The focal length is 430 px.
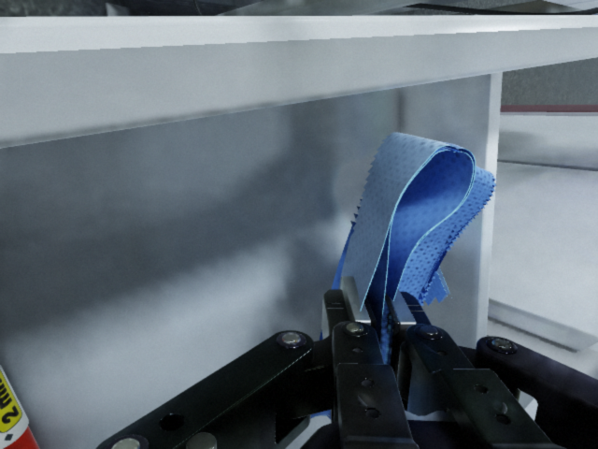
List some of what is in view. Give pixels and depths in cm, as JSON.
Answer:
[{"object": "blue cloth", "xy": [413, 173], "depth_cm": 12.8}]

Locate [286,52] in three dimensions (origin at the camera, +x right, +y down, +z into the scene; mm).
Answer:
(-3, -35, 88)

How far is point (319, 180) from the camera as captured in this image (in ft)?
0.892

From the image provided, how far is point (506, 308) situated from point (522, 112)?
1178 mm

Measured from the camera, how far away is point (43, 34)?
2.38 inches

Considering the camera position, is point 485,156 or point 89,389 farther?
point 485,156

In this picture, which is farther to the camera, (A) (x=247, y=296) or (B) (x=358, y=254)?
(A) (x=247, y=296)

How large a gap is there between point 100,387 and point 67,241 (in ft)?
0.250

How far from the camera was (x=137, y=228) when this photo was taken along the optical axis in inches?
8.07

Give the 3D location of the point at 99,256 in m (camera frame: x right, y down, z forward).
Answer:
(-0.092, 0.015, 0.196)

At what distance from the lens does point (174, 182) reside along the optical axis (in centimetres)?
21.2

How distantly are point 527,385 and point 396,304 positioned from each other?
0.144ft

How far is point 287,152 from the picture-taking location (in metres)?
0.251

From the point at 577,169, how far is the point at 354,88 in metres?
0.698

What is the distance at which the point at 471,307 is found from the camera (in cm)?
30.8

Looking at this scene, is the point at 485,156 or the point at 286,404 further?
the point at 485,156

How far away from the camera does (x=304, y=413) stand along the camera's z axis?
0.111m

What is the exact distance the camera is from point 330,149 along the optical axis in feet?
0.894
